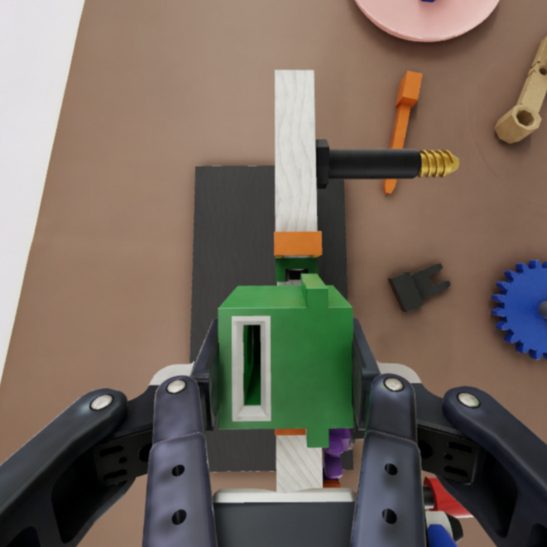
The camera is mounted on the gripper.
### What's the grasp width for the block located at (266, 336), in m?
0.048 metres

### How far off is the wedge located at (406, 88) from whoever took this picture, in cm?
38.0 centimetres

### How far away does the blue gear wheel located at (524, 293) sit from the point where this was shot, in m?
0.352 metres

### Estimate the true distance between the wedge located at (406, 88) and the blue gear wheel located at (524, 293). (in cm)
26.2 centimetres

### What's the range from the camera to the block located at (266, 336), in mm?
118 millimetres

